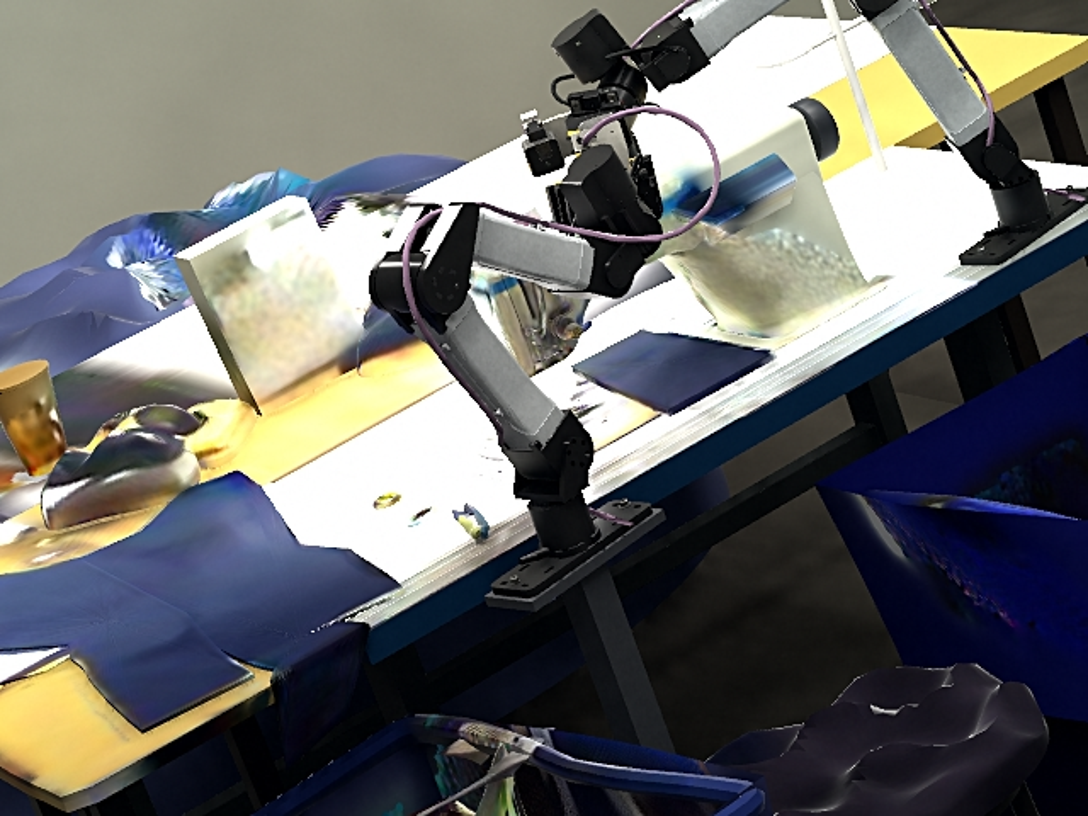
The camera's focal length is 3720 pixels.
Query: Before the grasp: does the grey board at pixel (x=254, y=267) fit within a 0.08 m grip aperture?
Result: No
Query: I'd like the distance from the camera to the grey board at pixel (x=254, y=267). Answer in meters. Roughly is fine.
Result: 4.9
